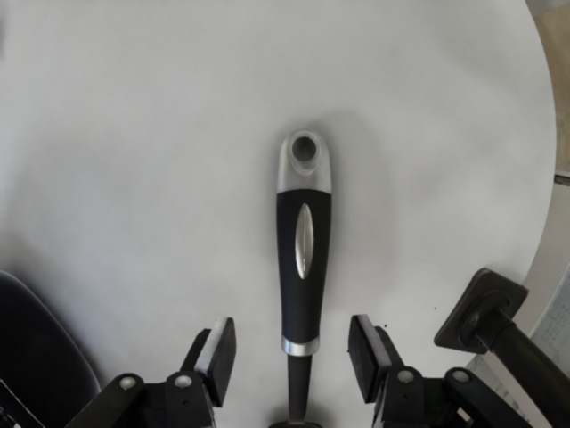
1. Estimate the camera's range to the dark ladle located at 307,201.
0.126 m
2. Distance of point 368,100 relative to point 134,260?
0.188 m
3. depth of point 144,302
0.171 m
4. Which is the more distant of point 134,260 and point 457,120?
point 134,260
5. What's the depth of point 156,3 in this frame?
0.119 m
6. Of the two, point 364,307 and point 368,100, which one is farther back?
point 364,307
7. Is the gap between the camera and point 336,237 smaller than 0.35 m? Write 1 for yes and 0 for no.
1
